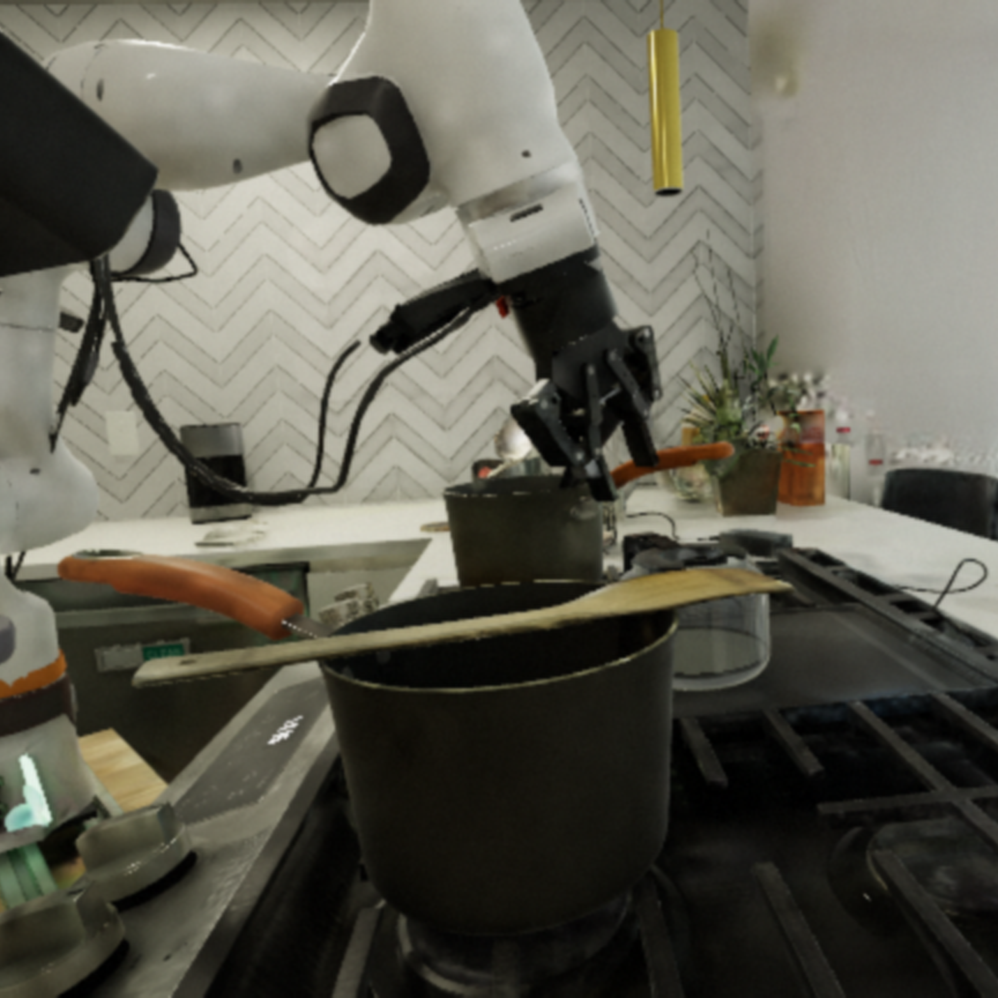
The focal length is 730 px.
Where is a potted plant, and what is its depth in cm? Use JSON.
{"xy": [733, 483], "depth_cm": 151.8}
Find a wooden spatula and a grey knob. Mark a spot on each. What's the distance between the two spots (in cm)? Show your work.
Wooden spatula: pixel (731, 583), depth ~ 38.2 cm
Grey knob: pixel (31, 948), depth ~ 32.4 cm
Offset in the image plane ~ 35.9 cm
Depth offset = 38.2 - 32.4 = 5.8 cm
Distance = sqrt(offset in the image plane**2 + depth offset**2) = sqrt(35.9**2 + 5.8**2) = 36.4 cm
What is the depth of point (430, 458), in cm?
207.8
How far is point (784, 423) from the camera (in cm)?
165.6
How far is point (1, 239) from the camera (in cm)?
17.1
